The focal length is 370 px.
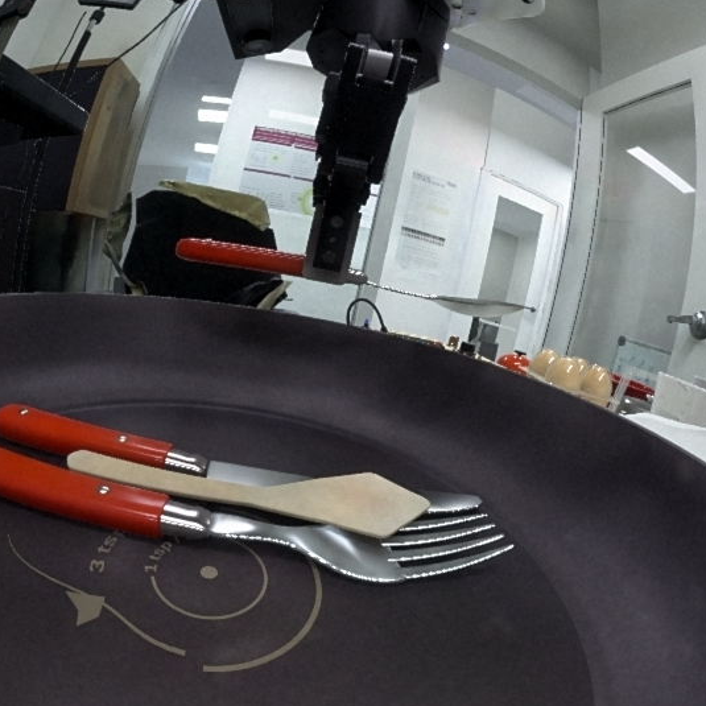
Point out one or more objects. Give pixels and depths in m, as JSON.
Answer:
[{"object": "clear plastic cup", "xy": [694, 400], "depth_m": 0.205}, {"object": "fork", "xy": [367, 554], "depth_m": 0.101}, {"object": "wooden utensil", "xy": [350, 500], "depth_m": 0.120}, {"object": "spoon", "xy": [198, 246], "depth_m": 0.164}]

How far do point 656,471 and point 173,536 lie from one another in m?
0.165

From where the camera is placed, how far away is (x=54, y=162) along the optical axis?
0.824m

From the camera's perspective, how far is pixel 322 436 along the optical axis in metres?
0.188

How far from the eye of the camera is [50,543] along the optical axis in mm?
69

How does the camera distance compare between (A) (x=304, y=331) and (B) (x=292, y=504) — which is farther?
(A) (x=304, y=331)

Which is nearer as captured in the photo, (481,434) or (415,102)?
(481,434)

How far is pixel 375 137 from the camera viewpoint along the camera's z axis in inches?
5.14

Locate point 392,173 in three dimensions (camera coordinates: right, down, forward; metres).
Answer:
(0.155, -0.713, 1.355)

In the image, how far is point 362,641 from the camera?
7.0 cm

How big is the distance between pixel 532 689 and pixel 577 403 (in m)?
0.123

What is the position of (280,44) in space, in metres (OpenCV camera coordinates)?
(-0.049, -0.212, 0.191)

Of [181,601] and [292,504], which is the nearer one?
[181,601]

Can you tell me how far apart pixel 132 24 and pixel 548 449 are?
2.014 m

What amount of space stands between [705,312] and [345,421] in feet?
4.006

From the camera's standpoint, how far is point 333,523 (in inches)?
4.19

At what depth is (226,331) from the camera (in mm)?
216

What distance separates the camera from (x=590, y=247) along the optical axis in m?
1.377
